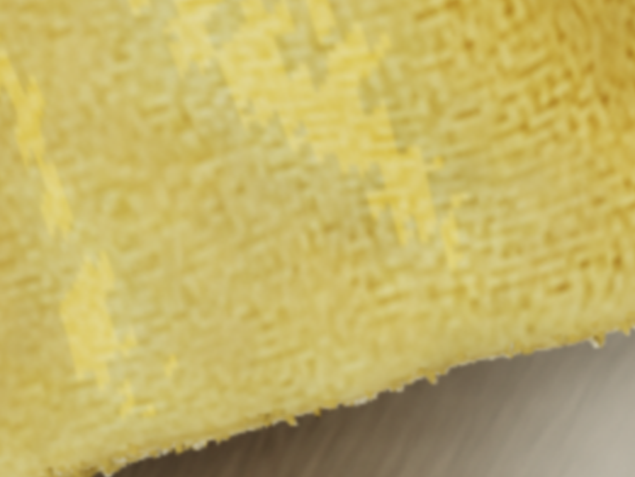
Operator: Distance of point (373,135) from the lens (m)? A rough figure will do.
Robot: That's 0.17 meters.
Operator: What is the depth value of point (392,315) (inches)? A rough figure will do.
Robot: Approximately 7 inches.
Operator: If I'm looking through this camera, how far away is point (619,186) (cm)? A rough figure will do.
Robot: It's about 16 centimeters away.
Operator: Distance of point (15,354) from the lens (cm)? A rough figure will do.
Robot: Approximately 19 centimeters.
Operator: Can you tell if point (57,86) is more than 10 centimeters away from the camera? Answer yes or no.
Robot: yes
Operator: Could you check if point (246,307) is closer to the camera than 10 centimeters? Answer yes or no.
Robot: no
